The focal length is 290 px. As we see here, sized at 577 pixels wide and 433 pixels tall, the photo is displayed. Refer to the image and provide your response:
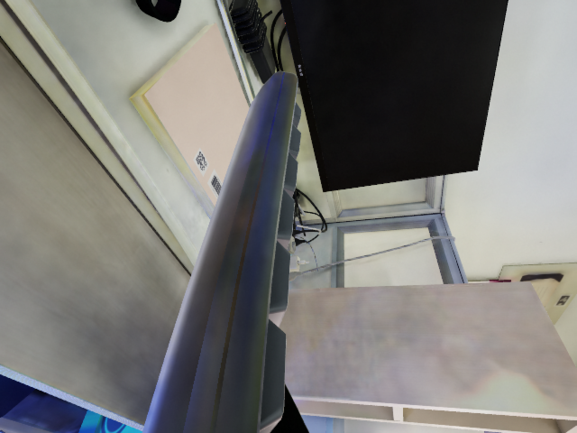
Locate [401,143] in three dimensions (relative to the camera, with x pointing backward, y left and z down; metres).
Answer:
(-0.590, -0.228, -0.146)

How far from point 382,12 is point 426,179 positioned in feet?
1.459

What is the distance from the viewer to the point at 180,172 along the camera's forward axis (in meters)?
0.312

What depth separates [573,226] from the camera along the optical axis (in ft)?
2.831

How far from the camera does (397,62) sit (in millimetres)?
495

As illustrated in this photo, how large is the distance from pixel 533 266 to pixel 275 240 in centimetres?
125.4

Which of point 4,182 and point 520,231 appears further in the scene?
point 520,231

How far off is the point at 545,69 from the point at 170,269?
80.3 cm

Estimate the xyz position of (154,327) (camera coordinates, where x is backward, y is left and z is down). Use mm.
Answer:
(-337, 154, 127)

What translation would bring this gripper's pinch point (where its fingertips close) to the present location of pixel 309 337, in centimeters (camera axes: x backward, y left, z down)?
(-44.1, -5.3, 17.4)

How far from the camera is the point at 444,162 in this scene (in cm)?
60.7

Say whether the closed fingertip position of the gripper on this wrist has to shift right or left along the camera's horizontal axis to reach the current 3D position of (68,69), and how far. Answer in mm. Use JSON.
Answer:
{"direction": "left", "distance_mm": 145}

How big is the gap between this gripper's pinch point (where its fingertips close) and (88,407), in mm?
271

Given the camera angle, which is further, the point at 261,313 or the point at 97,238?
the point at 97,238

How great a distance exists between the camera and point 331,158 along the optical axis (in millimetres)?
628

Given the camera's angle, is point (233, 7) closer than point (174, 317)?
No

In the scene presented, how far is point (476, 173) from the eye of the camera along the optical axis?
78.6 cm

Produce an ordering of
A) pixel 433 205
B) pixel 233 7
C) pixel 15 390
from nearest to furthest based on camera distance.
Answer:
1. pixel 233 7
2. pixel 15 390
3. pixel 433 205

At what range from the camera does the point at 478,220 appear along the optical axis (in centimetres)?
89.5

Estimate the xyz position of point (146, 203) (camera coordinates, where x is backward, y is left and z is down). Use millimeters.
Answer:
(-317, 153, -14)

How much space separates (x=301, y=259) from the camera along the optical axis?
2.763 ft

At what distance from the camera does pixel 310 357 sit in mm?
515

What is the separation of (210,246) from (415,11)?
0.539 m

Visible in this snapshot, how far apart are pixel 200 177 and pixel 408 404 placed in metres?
0.433

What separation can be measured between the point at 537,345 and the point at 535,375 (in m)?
0.047

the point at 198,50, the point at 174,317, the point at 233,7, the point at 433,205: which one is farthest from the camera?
the point at 433,205

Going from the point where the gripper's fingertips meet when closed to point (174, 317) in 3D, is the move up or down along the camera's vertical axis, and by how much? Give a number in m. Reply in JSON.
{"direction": "down", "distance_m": 0.077}
